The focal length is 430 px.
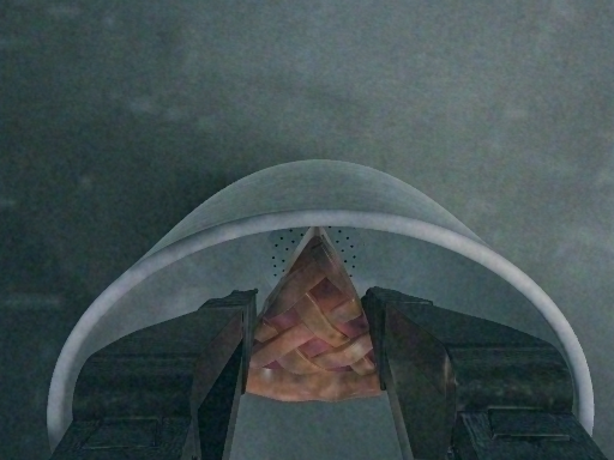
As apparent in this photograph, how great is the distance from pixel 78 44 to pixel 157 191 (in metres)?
0.064

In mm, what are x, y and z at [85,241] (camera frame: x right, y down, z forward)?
(-103, 5, 200)

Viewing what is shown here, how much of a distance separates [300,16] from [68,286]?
0.538 feet

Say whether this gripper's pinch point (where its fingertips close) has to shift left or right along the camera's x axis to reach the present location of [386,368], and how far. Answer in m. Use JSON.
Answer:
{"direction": "right", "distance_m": 0.022}

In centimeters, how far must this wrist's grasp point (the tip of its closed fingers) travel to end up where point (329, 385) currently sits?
3.4

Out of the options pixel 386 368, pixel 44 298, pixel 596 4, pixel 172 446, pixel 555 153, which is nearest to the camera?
pixel 172 446

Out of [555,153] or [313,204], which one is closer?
[313,204]

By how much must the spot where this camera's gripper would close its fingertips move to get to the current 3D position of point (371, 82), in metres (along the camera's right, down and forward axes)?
(0.025, -0.083, 0.020)

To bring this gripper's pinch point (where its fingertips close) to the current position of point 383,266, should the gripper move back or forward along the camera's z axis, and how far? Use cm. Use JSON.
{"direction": "forward", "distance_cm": 4.5}

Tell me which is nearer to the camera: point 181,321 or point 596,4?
point 181,321

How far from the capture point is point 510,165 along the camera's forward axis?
185 millimetres

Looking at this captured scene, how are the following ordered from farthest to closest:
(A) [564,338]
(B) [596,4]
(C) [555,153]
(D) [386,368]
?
(C) [555,153], (B) [596,4], (D) [386,368], (A) [564,338]

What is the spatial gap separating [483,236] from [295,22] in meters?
0.124

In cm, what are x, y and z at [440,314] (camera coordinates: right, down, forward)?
(3.3, 2.1, 10.4)

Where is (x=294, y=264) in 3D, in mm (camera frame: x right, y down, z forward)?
(-4, 11, 132)

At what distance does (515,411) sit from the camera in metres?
0.071

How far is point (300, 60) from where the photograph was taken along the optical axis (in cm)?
17.0

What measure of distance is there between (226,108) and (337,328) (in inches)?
3.92

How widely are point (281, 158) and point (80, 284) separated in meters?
0.117

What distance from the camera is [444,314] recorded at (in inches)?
4.11

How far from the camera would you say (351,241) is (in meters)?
0.193

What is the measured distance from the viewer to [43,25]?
0.166 metres

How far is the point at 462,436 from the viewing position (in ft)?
0.230

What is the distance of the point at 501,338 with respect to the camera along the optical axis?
81mm

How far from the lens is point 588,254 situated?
201mm

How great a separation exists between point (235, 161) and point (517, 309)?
12.4 cm

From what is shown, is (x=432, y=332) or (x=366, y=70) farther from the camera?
(x=366, y=70)
